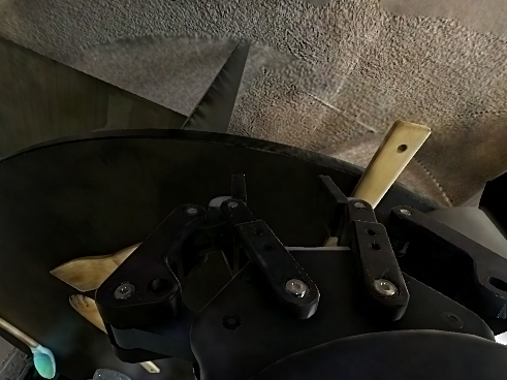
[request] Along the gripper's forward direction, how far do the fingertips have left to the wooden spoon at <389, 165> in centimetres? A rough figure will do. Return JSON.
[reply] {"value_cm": 4}
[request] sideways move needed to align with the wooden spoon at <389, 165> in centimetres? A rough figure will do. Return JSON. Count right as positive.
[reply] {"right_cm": 9}
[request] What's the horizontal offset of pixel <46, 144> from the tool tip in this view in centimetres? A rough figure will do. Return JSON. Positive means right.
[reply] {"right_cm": -21}
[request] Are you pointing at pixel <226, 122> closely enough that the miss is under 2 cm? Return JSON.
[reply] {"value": false}
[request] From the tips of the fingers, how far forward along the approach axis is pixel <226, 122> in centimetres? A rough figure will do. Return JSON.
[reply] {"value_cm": 27}
